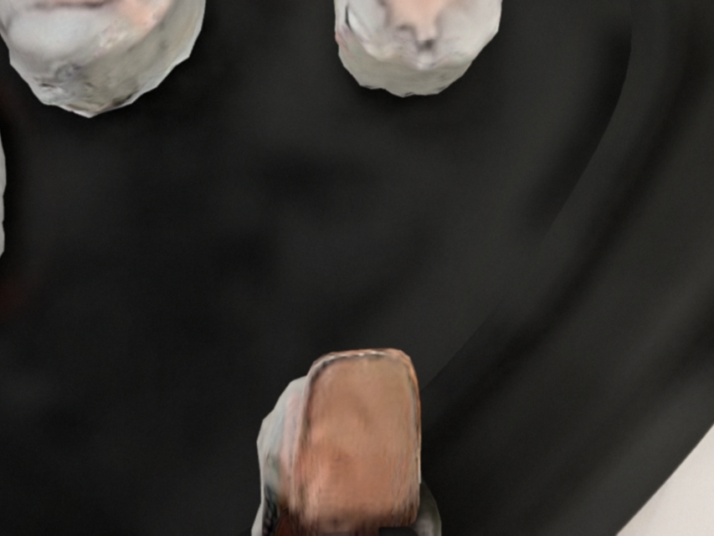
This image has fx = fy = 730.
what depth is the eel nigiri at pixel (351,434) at 9.8 cm
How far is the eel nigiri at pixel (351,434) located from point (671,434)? 7.7 cm
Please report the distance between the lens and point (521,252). 19.7 cm
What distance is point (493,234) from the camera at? 19.6 cm
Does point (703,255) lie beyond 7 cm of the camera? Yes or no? yes
